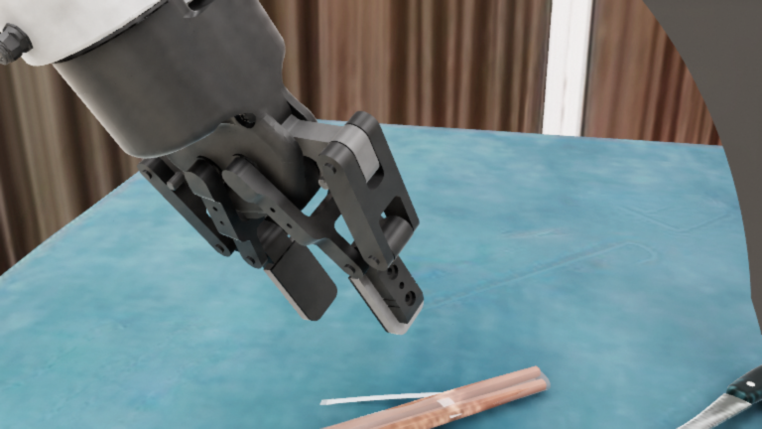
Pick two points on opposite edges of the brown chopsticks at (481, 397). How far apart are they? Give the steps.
Actual span: about 12.1 cm
Edge pixels: (358, 417), (550, 386)
Apparent span = sqrt((550 - 358)^2 + (417 - 386)^2) = 194 px
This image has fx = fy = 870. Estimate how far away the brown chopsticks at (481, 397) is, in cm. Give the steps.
Distance = focal length * actual span / apparent span = 870 * 12.1 / 194 = 54.3 cm
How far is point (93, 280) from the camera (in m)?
0.667
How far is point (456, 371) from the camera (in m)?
0.555
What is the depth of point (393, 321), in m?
0.367
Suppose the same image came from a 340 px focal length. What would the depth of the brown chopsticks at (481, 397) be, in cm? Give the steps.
Distance = focal length * actual span / apparent span = 340 * 12.1 / 194 = 21.2 cm
